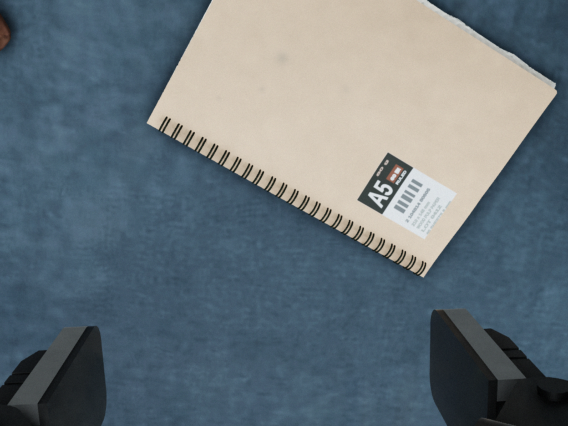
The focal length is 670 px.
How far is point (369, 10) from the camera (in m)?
0.409
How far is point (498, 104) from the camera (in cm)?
42.3
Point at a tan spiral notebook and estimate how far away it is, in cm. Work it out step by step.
Position in the image: (406, 147)
Opposite edges: (203, 15), (495, 179)
Apparent span = sqrt((495 - 203)^2 + (179 - 15)^2) = 335 px
Real span ≈ 21.3 cm
Depth = focal length * real span / apparent span = 670 * 21.3 / 335 = 42.6 cm
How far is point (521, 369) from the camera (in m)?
0.126
